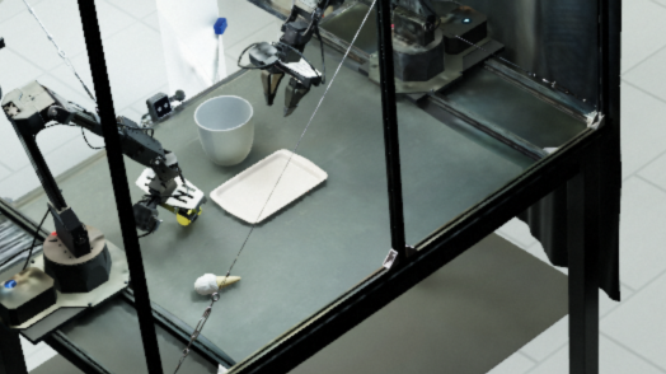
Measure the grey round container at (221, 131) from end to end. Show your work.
True size ≈ 14.9 cm
Opposite edges: (224, 95), (224, 165)
Apparent size = 165 − 95 = 70 px
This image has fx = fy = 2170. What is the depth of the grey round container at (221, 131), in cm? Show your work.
Depth = focal length × true size ÷ apparent size = 2170 × 14.9 ÷ 70 = 461.9 cm
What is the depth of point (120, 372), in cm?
413.8
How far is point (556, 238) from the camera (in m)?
4.949
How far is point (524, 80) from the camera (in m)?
4.691
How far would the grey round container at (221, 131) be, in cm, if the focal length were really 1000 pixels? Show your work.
Depth = focal length × true size ÷ apparent size = 1000 × 14.9 ÷ 70 = 212.9 cm
